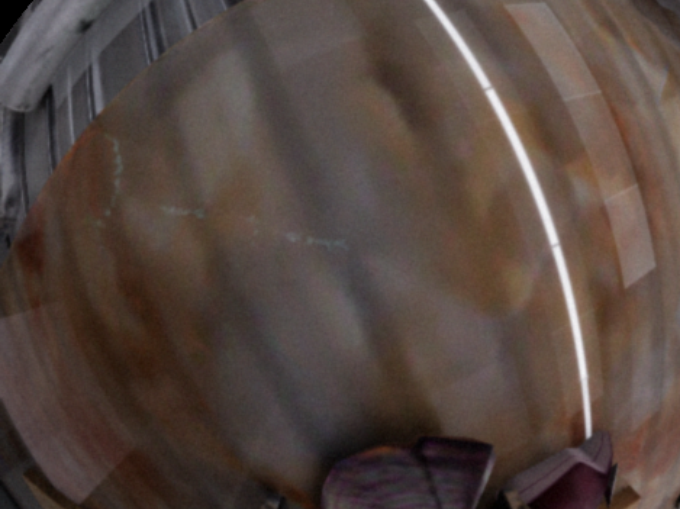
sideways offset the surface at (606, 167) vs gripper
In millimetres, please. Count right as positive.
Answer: 84
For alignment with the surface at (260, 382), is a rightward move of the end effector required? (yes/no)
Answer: no
